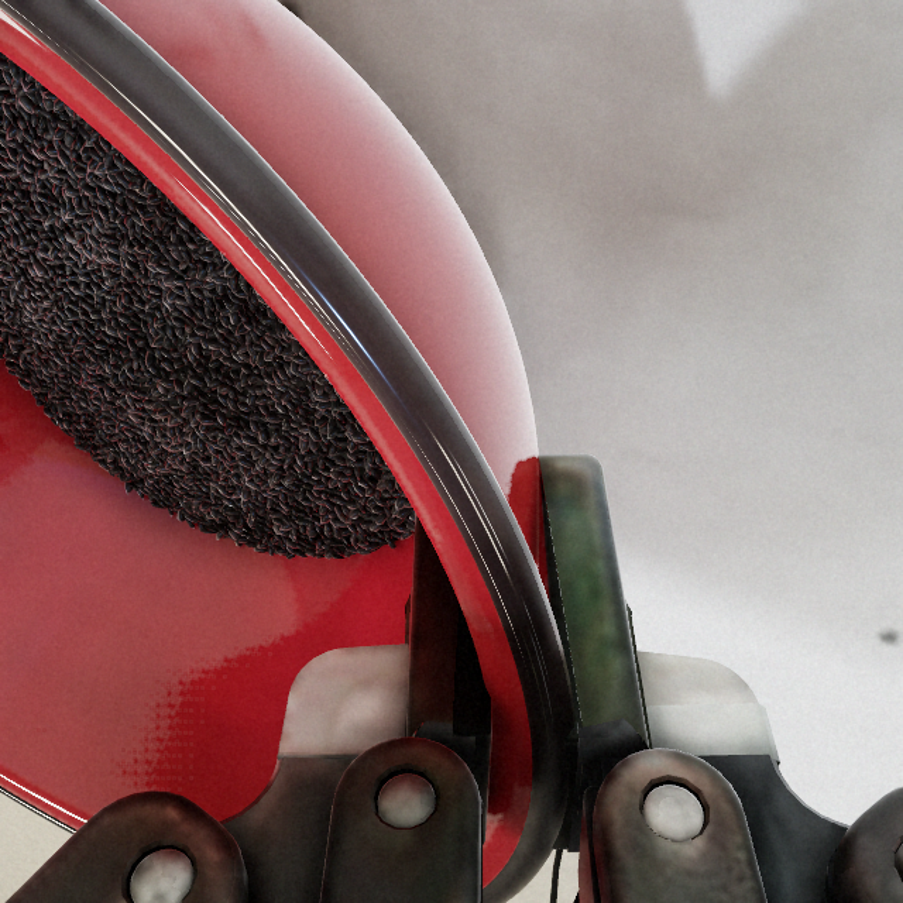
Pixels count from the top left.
[INFO] the black grains at (117, 335) lateral offset relative to the gripper: left by 5.9 centimetres
[INFO] forward gap from fingertips along the approach axis to the black grains at (117, 335): 4.5 centimetres
